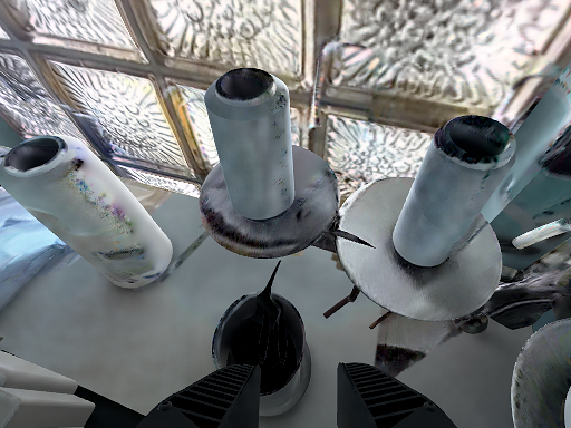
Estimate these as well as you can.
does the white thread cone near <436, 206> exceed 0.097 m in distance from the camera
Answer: Yes.
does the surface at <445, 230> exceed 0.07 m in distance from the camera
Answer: Yes.
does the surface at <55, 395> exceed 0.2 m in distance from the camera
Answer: Yes.
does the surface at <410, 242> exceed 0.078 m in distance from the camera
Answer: Yes.
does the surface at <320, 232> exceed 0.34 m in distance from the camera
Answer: No.
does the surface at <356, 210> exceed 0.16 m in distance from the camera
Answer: Yes.
